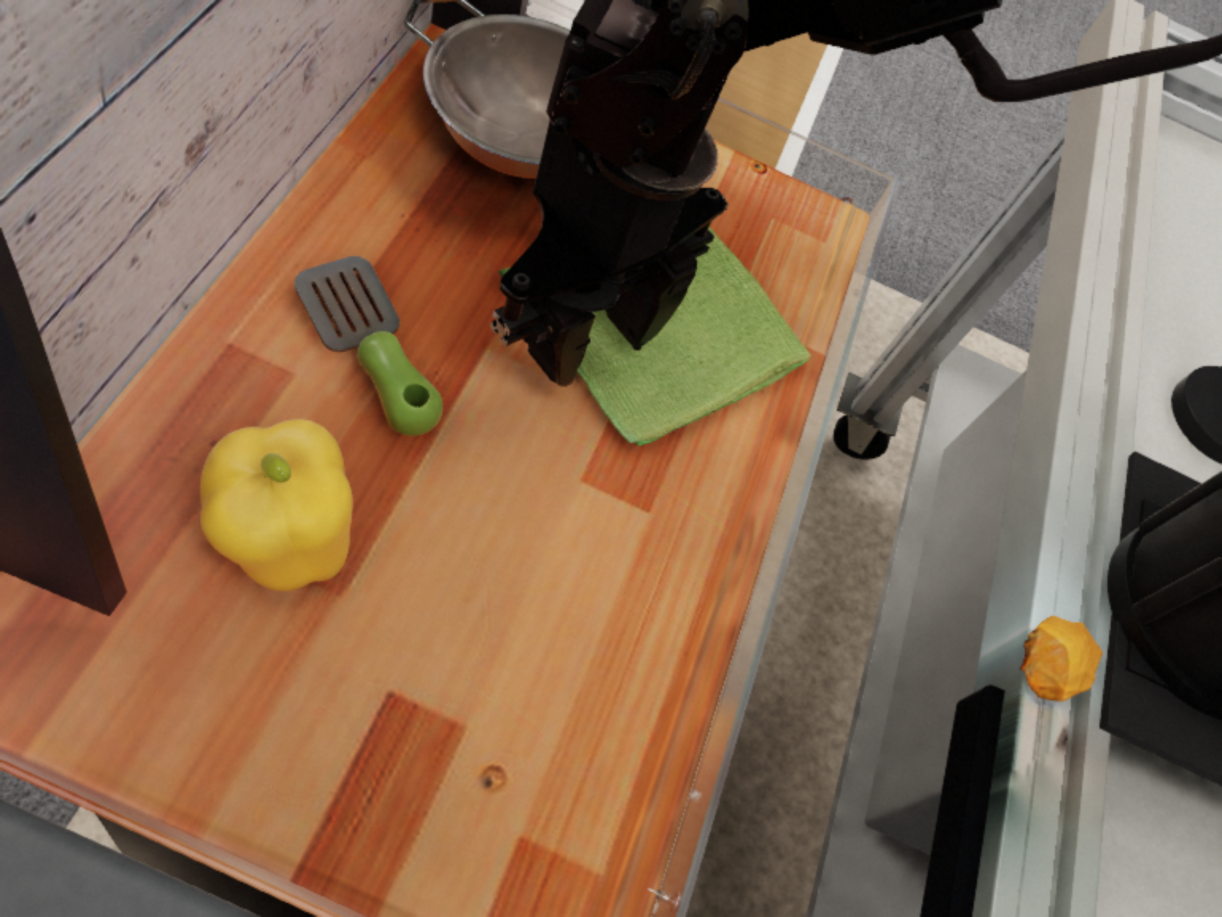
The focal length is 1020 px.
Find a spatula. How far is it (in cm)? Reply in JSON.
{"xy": [422, 409], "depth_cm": 38.6}
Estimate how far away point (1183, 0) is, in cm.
178.5
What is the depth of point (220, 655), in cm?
34.2
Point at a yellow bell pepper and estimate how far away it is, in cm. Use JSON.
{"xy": [290, 505], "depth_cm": 31.7}
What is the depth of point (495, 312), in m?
0.36
